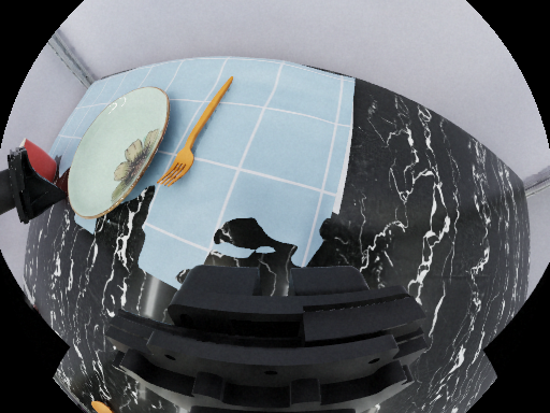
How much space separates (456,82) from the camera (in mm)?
154

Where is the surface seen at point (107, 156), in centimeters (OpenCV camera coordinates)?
(-22.9, -6.8, 18.9)

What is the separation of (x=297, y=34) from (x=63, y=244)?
0.472m

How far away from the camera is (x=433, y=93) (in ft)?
0.645

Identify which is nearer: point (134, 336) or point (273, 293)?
point (134, 336)

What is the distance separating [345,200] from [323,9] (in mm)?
243

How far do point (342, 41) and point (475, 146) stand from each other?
28.0cm

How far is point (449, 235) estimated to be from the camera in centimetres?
15.8

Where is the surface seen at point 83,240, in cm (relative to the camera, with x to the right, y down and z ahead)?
(-26.3, 4.6, 16.9)

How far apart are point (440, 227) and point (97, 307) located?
425mm

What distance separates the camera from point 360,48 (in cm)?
18.9

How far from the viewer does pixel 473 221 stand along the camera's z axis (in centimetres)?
16.0

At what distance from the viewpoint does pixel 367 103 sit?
8.15 inches

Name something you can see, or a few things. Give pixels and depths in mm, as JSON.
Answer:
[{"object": "orange fork", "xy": [185, 157], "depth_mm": 185}, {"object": "light green plate", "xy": [141, 133], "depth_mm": 193}]

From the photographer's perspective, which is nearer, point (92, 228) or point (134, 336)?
point (134, 336)

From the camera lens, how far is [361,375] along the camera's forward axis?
0.095 ft

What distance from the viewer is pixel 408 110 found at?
0.206 meters
